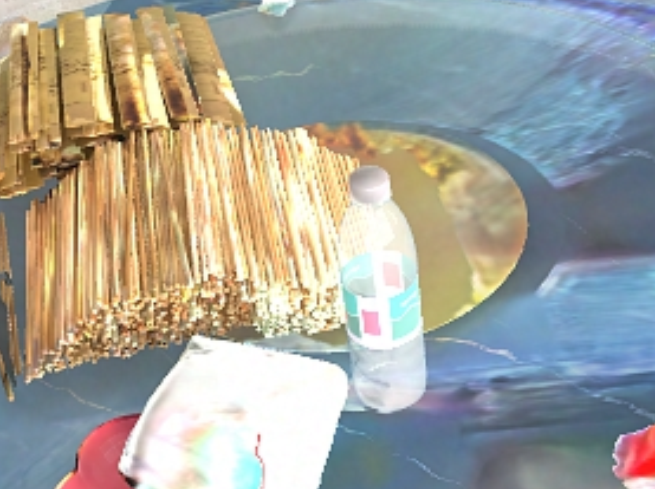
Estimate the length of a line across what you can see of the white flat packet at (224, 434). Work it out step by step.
True span ≈ 15.7 cm
Edge pixels: (144, 407), (323, 467)
Span in pixels = sqrt((323 - 144)^2 + (467 - 407)^2) = 189 px
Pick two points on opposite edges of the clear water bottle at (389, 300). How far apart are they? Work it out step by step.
True span ≈ 6.4 cm
Edge pixels: (342, 304), (418, 298)
Span in pixels = sqrt((418 - 342)^2 + (304 - 298)^2) = 76 px
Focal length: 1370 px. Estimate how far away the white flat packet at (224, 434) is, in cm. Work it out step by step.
Distance = focal length * true span / span in pixels = 1370 * 15.7 / 189 = 113.8 cm
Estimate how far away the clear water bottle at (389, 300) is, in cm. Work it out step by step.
Distance = focal length * true span / span in pixels = 1370 * 6.4 / 76 = 115.4 cm
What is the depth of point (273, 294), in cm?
128.9
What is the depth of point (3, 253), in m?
1.433
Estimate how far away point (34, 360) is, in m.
1.284
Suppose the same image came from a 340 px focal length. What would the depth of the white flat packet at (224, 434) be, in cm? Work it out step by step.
Distance = focal length * true span / span in pixels = 340 * 15.7 / 189 = 28.2 cm
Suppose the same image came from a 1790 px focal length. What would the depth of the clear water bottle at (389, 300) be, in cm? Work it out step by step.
Distance = focal length * true span / span in pixels = 1790 * 6.4 / 76 = 150.7 cm
